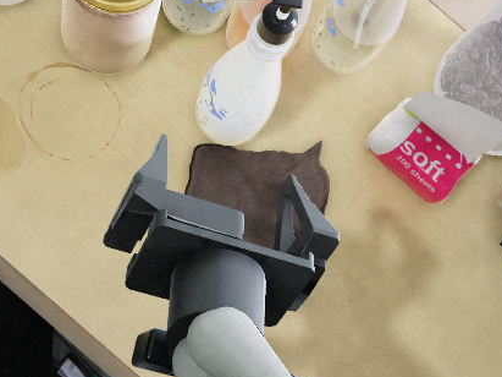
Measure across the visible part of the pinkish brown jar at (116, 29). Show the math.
Actual size: about 8.4 cm
Edge pixels: (62, 20), (152, 35)
Apparent size = sqrt((152 - 62)^2 + (35 - 20)^2) = 91 px
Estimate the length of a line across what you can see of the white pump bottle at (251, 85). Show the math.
Actual size: about 6.5 cm
Edge pixels: (212, 66), (277, 98)
Apparent size = sqrt((277 - 212)^2 + (98 - 66)^2) = 72 px
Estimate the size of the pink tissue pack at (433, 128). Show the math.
Actual size: about 9.4 cm
Edge pixels: (405, 99), (470, 168)
Apparent size = sqrt((470 - 405)^2 + (168 - 99)^2) = 95 px
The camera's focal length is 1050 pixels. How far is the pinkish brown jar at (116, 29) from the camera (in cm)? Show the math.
Distance from the camera = focal length * actual size / apparent size = 1050 * 8.4 / 91 = 96.9 cm
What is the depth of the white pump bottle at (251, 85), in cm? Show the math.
Distance from the camera = focal length * actual size / apparent size = 1050 * 6.5 / 72 = 94.8 cm
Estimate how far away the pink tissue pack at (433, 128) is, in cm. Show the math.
Distance from the camera = focal length * actual size / apparent size = 1050 * 9.4 / 95 = 103.9 cm
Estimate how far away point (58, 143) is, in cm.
100.7
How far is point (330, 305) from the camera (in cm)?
101.8
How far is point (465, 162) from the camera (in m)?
1.041
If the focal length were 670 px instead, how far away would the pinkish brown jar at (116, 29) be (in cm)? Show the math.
Distance from the camera = focal length * actual size / apparent size = 670 * 8.4 / 91 = 61.8 cm
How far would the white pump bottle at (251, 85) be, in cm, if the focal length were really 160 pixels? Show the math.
Distance from the camera = focal length * actual size / apparent size = 160 * 6.5 / 72 = 14.4 cm
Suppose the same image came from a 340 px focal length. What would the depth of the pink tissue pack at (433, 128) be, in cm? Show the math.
Distance from the camera = focal length * actual size / apparent size = 340 * 9.4 / 95 = 33.6 cm
